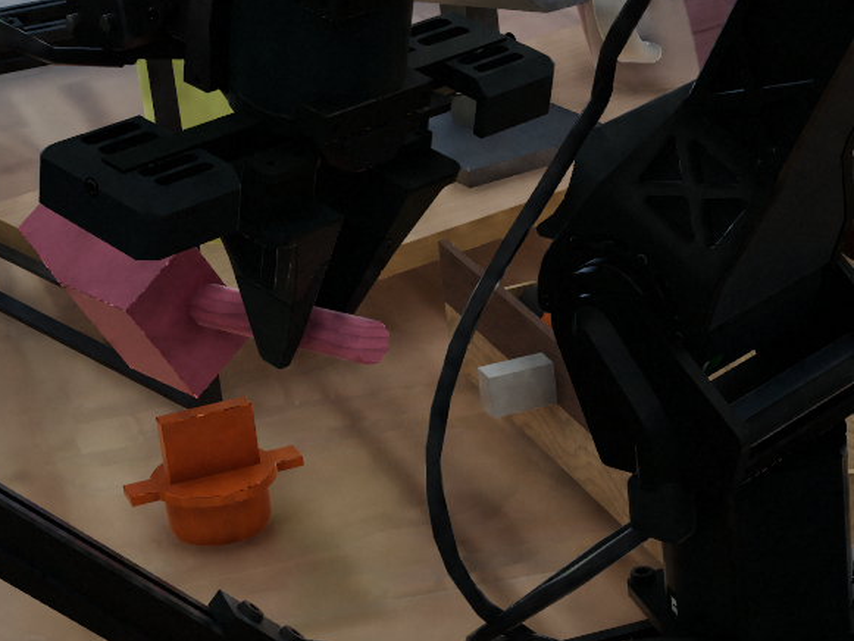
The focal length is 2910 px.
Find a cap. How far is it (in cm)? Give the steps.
Position in the image: (219, 487)
Endpoints: (173, 534), (252, 404)
Span in the image = √((252 − 173)² + (534 − 404)²) = 152 px
True span ≈ 5.5 cm
Distance from the camera = focal length × true span / span in the image = 2910 × 5.5 / 152 = 105.3 cm
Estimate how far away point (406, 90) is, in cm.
91.6
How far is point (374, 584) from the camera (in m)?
1.005
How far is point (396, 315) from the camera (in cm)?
123.9
